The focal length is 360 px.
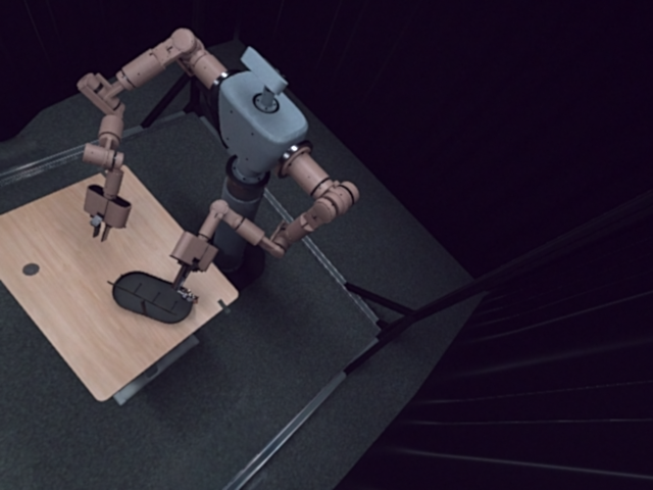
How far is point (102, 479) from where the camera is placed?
1.59 m

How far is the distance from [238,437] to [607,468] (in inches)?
61.26

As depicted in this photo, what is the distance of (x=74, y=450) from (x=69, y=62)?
220.7 centimetres

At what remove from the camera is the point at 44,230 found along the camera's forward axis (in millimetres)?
1359

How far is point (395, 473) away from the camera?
5.470 feet

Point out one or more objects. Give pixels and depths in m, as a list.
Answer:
- dark key stand [146,286]: 1.396 m

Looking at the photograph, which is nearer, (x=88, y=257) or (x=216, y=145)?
(x=88, y=257)

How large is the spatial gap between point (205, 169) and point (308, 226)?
1521mm

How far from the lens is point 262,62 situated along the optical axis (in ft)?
3.29

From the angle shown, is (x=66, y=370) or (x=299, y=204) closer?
(x=66, y=370)

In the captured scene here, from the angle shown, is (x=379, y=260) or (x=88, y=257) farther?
(x=379, y=260)

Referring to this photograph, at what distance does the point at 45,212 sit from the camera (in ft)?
4.55

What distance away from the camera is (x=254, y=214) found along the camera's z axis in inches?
66.30

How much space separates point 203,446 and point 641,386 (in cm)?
181.6

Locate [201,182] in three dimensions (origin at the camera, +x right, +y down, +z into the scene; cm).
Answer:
(-85.5, -42.9, 243.0)

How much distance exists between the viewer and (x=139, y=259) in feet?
4.70

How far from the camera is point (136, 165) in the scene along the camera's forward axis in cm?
231.6

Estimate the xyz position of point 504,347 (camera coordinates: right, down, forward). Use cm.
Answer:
(100.4, 57.8, 200.1)
